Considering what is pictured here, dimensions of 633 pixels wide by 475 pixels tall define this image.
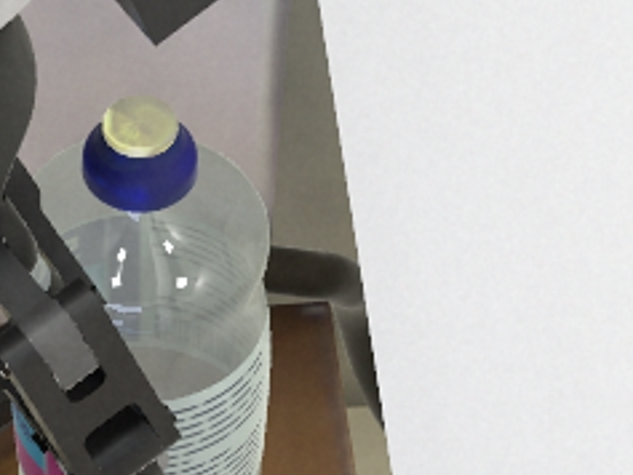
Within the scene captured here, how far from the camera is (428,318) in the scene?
3.072ft

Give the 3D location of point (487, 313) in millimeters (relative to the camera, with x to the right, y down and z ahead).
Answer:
(22, 10, 881)

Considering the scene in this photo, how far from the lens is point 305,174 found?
1.94 m

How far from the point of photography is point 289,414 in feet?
5.84

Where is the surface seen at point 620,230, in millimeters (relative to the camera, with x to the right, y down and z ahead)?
(35, -1, 774)

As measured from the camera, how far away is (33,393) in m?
1.45

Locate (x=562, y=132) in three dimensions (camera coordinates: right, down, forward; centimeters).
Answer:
(2.9, -1.3, 81.3)

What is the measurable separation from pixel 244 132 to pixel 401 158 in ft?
2.64

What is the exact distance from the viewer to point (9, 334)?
1.45m

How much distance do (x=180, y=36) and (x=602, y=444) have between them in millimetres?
939

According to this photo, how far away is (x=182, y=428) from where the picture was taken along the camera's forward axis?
1594 mm

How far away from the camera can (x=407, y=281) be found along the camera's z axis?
95.6 cm

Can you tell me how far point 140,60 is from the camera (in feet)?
5.69

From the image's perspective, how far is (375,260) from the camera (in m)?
0.99
